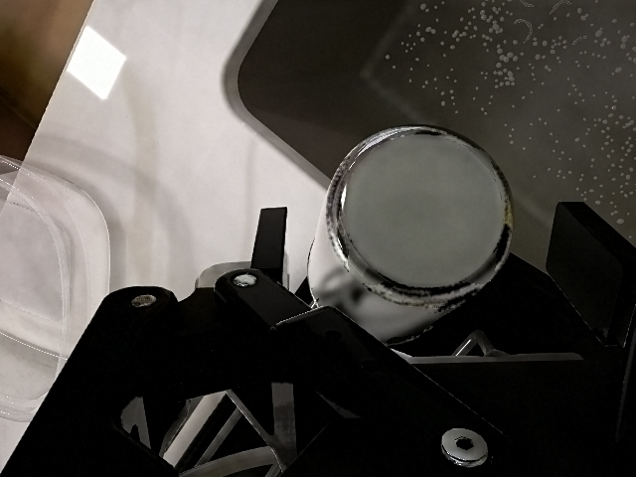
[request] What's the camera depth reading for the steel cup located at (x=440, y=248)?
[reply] Roughly 16.8 cm.
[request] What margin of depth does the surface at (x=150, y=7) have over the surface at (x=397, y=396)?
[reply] Roughly 23.4 cm.
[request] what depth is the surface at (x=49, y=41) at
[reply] Roughly 143.4 cm.
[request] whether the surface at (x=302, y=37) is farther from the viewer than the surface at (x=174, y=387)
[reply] Yep.
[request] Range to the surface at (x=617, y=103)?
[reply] Roughly 46.3 cm.
